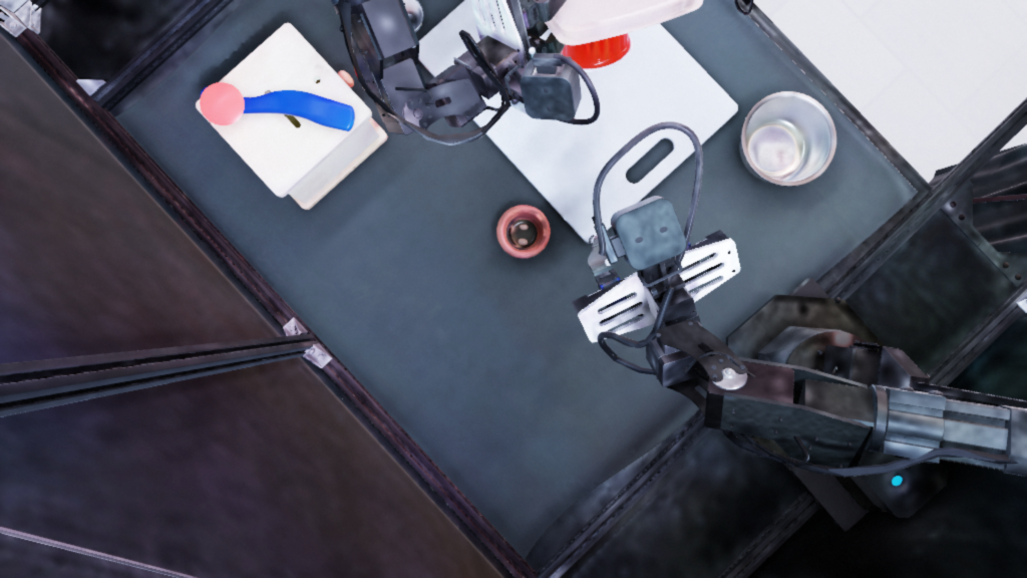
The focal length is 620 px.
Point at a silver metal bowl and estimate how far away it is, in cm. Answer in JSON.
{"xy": [796, 135], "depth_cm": 84.0}
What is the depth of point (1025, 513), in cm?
63.1
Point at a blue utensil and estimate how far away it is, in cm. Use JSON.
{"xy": [339, 115], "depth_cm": 71.6}
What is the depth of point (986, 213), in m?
1.206
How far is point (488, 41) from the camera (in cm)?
59.0
